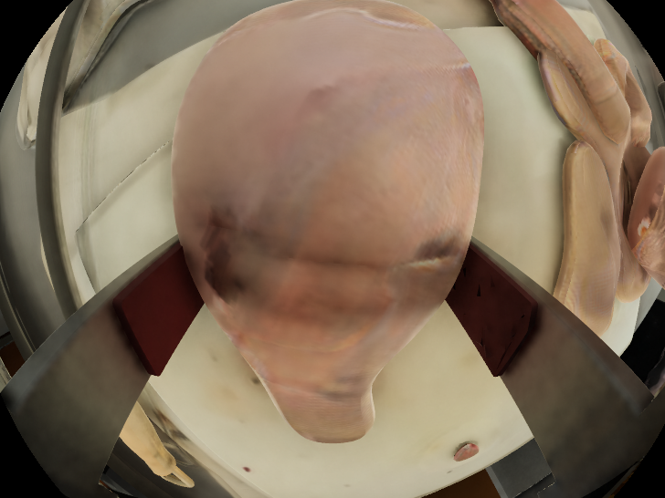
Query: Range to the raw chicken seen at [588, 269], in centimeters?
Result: Approximately 7.2 cm.
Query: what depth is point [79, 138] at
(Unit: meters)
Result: Approximately 0.080 m.
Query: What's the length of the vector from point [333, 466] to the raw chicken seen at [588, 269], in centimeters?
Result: Approximately 17.2 cm.
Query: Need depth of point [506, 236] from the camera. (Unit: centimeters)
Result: Approximately 8.7 cm.
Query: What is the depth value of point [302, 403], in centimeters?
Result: Approximately 7.0 cm.
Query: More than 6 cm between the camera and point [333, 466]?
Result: Yes.
